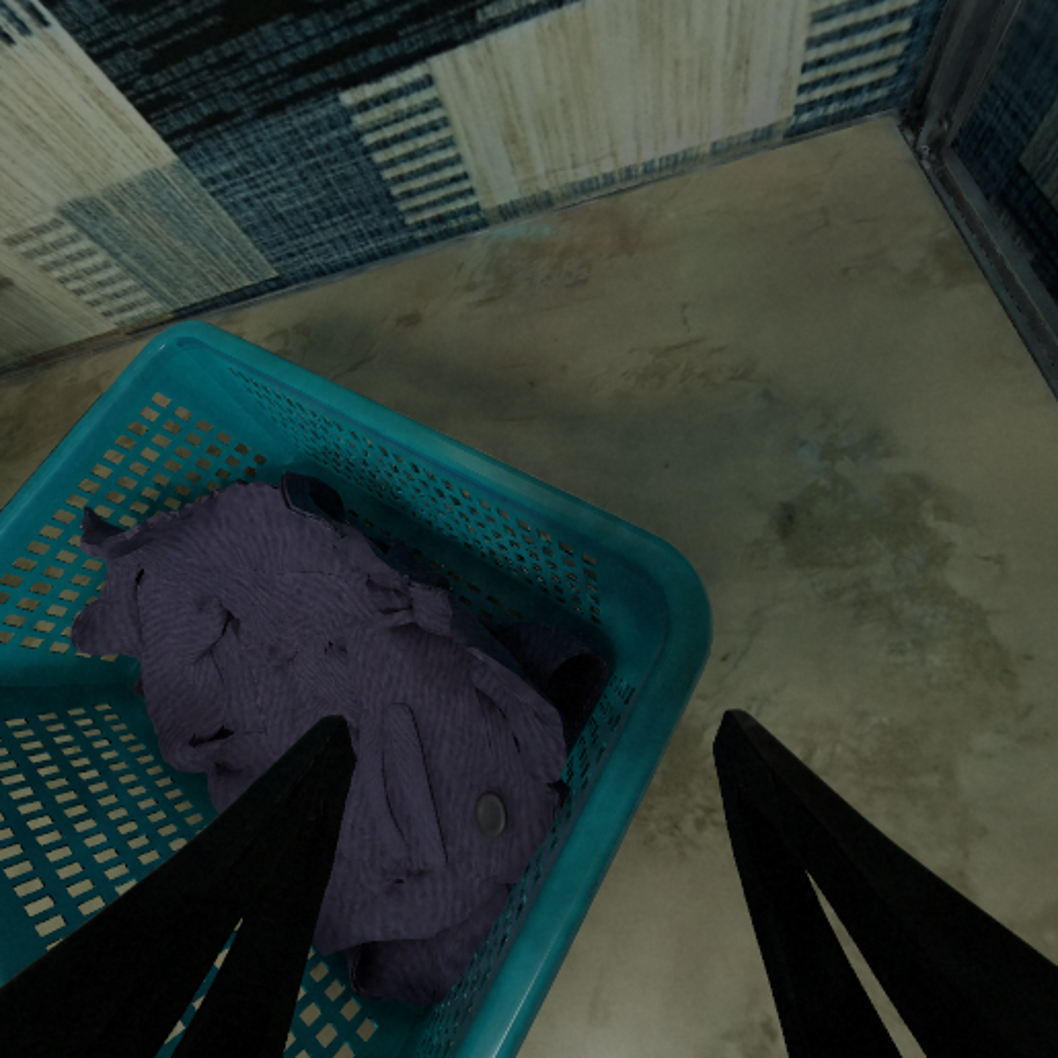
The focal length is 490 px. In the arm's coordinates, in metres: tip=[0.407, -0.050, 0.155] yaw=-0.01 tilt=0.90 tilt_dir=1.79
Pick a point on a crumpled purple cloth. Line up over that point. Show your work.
Crumpled purple cloth: at (455, 718)
Where the gripper would land: (605, 721)
Gap right in the image ≈ -0.069 m
Gap up in the image ≈ 0.001 m
Image right, in the arm's axes = (cos(yaw), sin(yaw)) = (cos(-0.01), sin(-0.01)) = (1.000, -0.010)
Image up, in the arm's axes = (-sin(yaw), cos(yaw)) = (0.010, 1.000)
Move = gap right × image right + gap up × image up = -0.069 × (1.000, -0.010) + 0.001 × (0.010, 1.000) = (-0.069, 0.002) m
Target = tip + move = (0.407, -0.050) + (-0.069, 0.002) = (0.338, -0.048) m
Distance to move = √((-0.069)² + 0.002²) = 0.069 m
Lined up before the move (within 0.02 m)? 0.069 ≥ 0.02, so no
